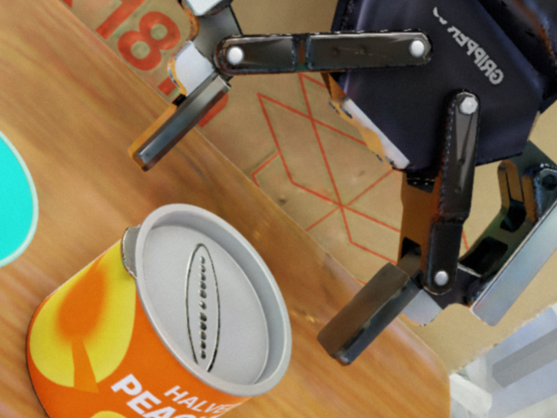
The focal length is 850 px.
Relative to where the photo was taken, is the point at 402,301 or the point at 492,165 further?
the point at 492,165

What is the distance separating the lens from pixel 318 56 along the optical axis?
25.8 cm

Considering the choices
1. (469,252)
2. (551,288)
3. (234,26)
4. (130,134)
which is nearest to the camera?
(234,26)

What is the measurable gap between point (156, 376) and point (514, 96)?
14.5 centimetres

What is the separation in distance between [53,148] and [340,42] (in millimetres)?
132

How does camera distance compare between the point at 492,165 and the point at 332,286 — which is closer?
the point at 332,286

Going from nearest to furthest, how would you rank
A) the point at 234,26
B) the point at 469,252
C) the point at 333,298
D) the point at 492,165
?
the point at 234,26 < the point at 469,252 < the point at 333,298 < the point at 492,165

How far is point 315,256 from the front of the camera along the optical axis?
0.437 m

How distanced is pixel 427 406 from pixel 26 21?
0.888 feet

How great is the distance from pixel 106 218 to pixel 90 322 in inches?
3.44

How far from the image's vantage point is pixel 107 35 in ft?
1.398

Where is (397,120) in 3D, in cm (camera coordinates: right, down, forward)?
(3.8, -2.8, 27.4)

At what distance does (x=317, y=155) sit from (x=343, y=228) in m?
0.049

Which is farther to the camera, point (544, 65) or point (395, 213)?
point (395, 213)

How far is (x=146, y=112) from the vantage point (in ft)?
1.285

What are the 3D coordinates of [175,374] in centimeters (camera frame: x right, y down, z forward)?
(-2.9, 4.6, 24.2)

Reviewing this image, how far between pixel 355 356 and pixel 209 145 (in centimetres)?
16.6

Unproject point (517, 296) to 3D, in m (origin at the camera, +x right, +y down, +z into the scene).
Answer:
(0.080, 0.029, 0.287)

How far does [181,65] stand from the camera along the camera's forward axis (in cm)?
25.9

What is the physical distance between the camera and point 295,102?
44.5 cm

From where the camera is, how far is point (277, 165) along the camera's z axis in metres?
0.462

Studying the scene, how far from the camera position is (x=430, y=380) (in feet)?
1.503

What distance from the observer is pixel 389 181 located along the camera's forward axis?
0.468 metres
